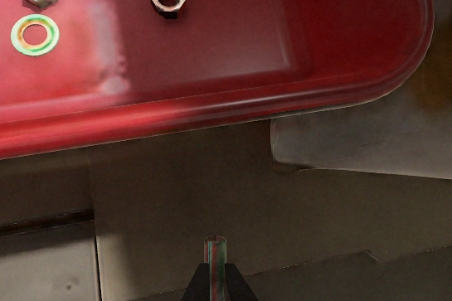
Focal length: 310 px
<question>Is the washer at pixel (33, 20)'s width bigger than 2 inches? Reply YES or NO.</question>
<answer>NO</answer>
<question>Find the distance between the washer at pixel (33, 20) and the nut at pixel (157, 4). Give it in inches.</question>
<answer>The straight-line distance between the washer at pixel (33, 20) and the nut at pixel (157, 4) is 1.8 inches.</answer>
